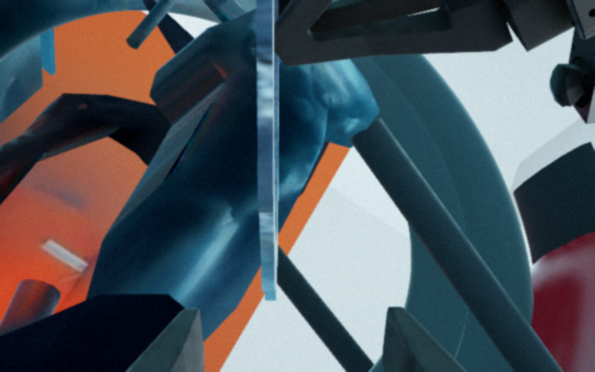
### Relative to the camera, is the surface at x=403, y=343 farther off than the surface at x=271, y=101?
No

### Which one is closer to the lens, the surface at x=376, y=35 or the surface at x=197, y=356, in this image?
Between the surface at x=376, y=35 and the surface at x=197, y=356, the lens is nearest to the surface at x=197, y=356.

### Is the surface at x=445, y=26 at a shallower depth than the surface at x=551, y=79?
Yes

### Not the pixel distance, the real one: how far is the surface at x=551, y=79 from the surface at x=376, y=35?
The 3D distance between the surface at x=551, y=79 and the surface at x=376, y=35 comes to 3.4 inches.

### Tell me how far into the scene the surface at x=343, y=47 sits, measured from the camera.
Measured from the camera, the surface at x=343, y=47 is 8.1 inches away.

### In the actual world, the surface at x=403, y=343 is how far from the surface at x=445, y=26?
The 3D distance between the surface at x=403, y=343 and the surface at x=445, y=26 comes to 5.1 inches.

